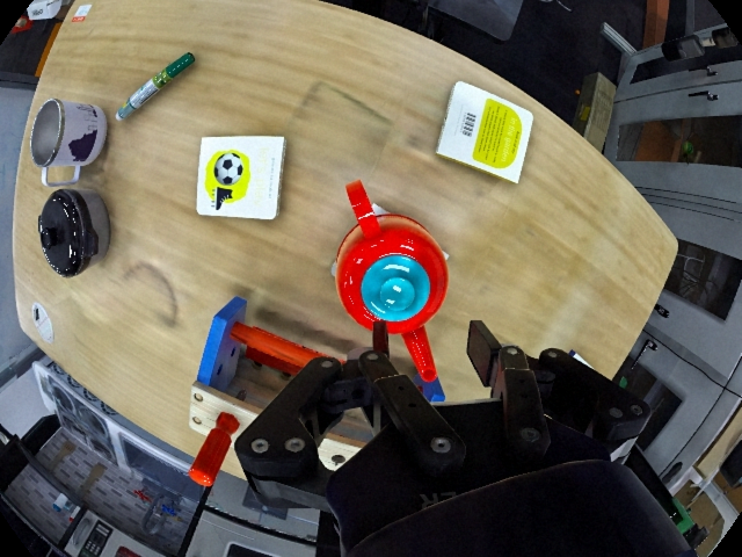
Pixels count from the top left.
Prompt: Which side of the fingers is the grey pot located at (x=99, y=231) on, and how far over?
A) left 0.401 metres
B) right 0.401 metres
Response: A

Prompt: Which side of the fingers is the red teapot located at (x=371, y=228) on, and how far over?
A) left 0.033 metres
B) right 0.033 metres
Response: A

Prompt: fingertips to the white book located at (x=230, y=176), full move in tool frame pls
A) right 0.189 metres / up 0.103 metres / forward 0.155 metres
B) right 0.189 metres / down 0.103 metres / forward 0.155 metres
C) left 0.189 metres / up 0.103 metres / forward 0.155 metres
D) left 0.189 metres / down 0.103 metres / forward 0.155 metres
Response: C

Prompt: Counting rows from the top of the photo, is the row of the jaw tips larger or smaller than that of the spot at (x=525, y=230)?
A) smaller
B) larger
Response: B

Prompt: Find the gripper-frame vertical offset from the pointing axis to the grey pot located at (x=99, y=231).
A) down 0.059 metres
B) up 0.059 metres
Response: B

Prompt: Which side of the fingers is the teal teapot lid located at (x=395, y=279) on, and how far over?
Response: Left 0.014 metres

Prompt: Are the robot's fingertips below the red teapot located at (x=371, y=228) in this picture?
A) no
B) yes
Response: B

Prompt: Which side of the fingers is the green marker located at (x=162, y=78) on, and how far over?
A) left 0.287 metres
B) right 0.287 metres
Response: A

